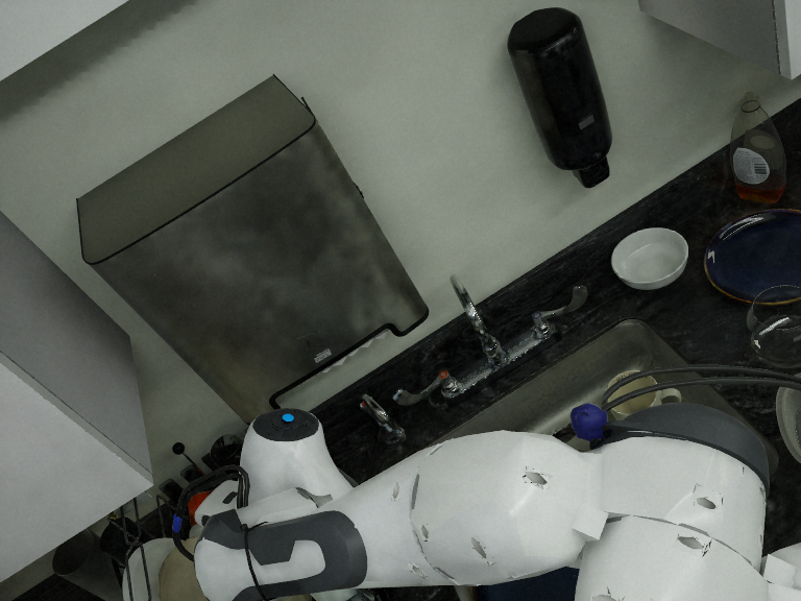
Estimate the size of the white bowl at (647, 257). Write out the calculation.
Actual size ≈ 13.8 cm
Edges: (611, 258), (687, 258)
Size in pixels = 687 - 611 = 76 px
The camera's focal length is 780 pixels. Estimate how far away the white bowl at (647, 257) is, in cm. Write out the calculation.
Distance = focal length * actual size / size in pixels = 780 * 13.8 / 76 = 141.6 cm
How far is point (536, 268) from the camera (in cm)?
146.2
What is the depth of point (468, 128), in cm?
124.3
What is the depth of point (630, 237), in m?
1.491
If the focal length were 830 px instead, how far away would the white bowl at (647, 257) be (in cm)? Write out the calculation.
Distance = focal length * actual size / size in pixels = 830 * 13.8 / 76 = 150.7 cm
